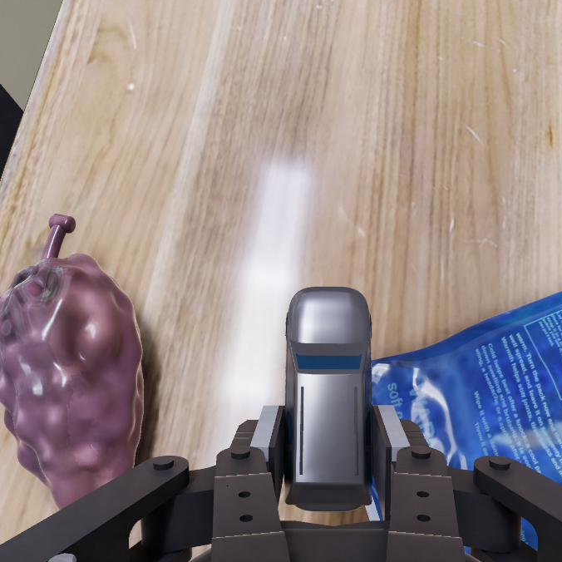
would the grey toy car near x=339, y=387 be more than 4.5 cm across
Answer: no
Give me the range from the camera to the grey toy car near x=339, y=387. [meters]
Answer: That's 0.175 m.
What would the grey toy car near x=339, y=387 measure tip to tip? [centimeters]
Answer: It comes to about 7.3 cm.
